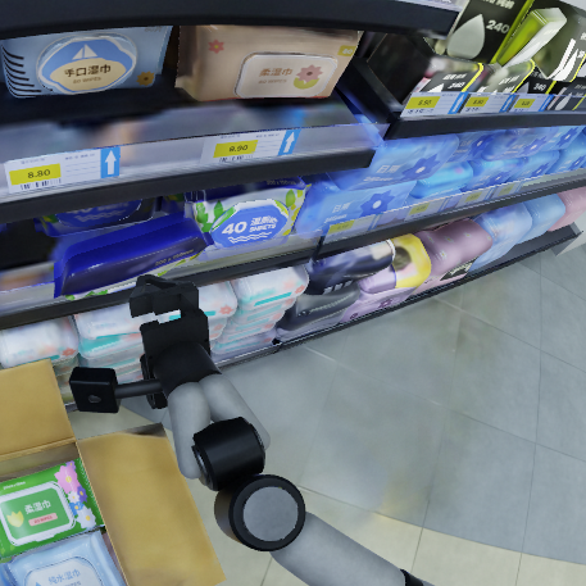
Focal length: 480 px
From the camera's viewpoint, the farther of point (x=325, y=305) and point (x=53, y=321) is point (x=325, y=305).
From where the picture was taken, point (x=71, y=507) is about 63.1 centimetres away.
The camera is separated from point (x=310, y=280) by 81.2 centimetres.
